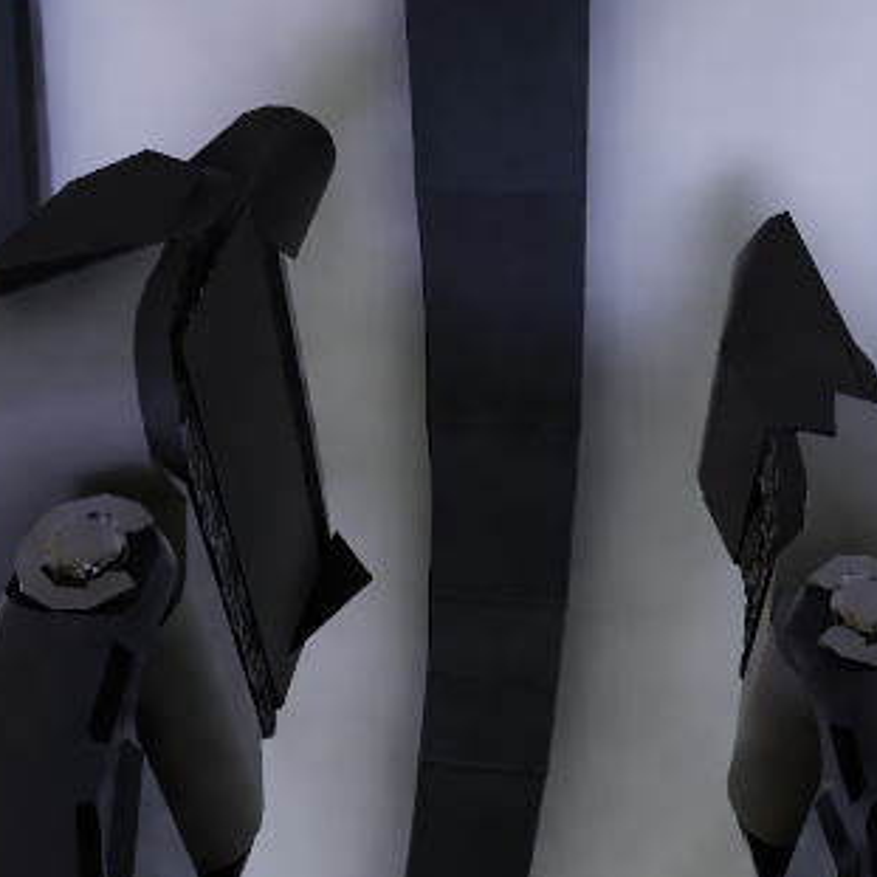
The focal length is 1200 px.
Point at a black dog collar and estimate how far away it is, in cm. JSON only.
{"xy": [500, 627], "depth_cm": 18.4}
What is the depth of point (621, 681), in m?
0.20
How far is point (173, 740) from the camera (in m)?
0.09
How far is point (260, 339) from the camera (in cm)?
10.4
